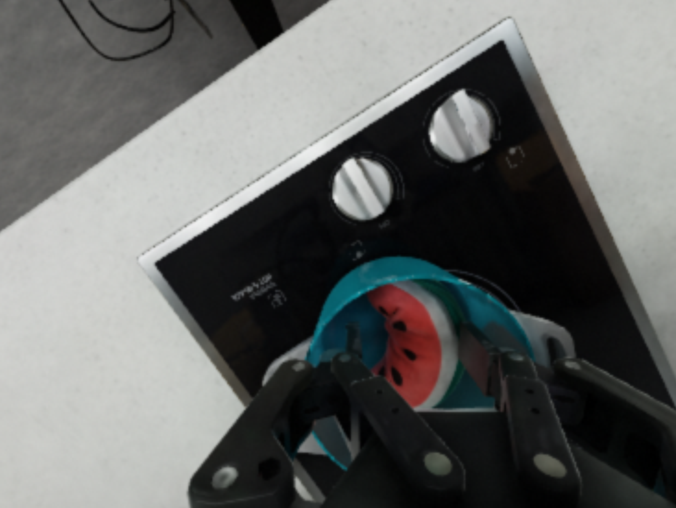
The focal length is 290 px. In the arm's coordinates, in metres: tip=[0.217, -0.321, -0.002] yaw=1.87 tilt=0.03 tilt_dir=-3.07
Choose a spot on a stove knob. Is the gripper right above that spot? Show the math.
Stove knob: pixel (451, 139)
Where the gripper would land: (405, 332)
Error right in the picture ≈ 0.034 m
Error up in the picture ≈ 0.115 m
Picture right, in the arm's axes = (cos(yaw), sin(yaw)) = (cos(1.87), sin(1.87)) = (-0.295, 0.956)
Picture up, in the arm's axes = (-sin(yaw), cos(yaw)) = (-0.956, -0.295)
Move = error right × picture right + error up × picture up = 0.034 × (-0.295, 0.956) + 0.115 × (-0.956, -0.295) = (-0.120, -0.001) m
Target = tip + move = (0.217, -0.321) + (-0.120, -0.001) = (0.097, -0.322) m
Distance to move = √((-0.120)² + (-0.001)²) = 0.120 m
Lined up (within 0.02 m)? 0.120 ≥ 0.02, so no
